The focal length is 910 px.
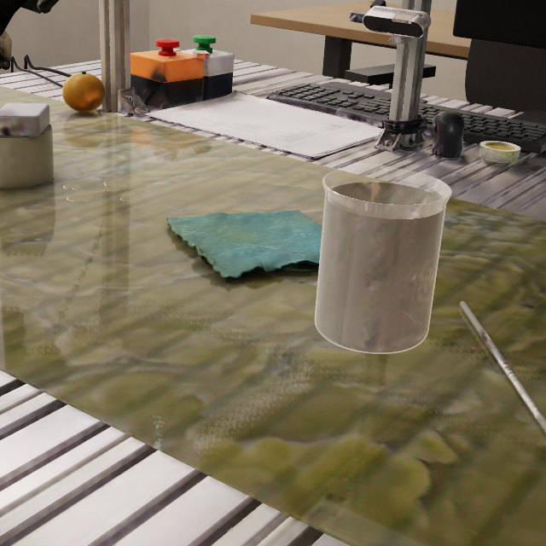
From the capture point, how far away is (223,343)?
68.7 cm

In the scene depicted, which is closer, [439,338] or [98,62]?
[439,338]

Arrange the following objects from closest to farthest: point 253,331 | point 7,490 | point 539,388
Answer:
point 7,490 < point 539,388 < point 253,331

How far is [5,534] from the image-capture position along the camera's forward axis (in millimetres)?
476

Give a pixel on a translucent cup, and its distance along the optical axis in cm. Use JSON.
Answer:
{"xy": [368, 267], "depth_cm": 65.3}

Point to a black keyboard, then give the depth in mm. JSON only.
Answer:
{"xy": [371, 110], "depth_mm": 1372}

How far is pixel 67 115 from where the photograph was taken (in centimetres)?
131.4

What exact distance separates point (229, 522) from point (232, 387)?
0.13 m

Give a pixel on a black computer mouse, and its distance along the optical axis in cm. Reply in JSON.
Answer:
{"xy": [453, 128], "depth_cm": 119.7}

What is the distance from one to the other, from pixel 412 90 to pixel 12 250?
2.053ft

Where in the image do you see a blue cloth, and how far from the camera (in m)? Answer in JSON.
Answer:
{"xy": [278, 232], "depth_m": 0.894}

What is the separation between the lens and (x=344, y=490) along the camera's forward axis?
0.53 m

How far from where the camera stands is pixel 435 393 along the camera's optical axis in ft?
2.08

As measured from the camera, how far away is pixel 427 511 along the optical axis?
1.682ft

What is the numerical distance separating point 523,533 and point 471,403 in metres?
0.14

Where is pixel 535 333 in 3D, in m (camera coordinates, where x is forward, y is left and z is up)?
(0.734, -0.211, -0.049)

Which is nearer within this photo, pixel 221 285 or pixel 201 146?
pixel 221 285

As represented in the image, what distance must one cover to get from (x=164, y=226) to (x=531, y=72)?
1.49m

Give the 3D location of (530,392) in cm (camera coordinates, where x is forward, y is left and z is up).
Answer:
(64.6, -18.2, -8.4)

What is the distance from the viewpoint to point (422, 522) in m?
0.50

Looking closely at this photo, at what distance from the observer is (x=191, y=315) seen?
2.390 ft

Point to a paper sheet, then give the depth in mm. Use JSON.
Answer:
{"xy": [281, 119], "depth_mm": 1349}

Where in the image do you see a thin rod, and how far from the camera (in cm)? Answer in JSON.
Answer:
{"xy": [473, 320], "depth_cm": 74.0}
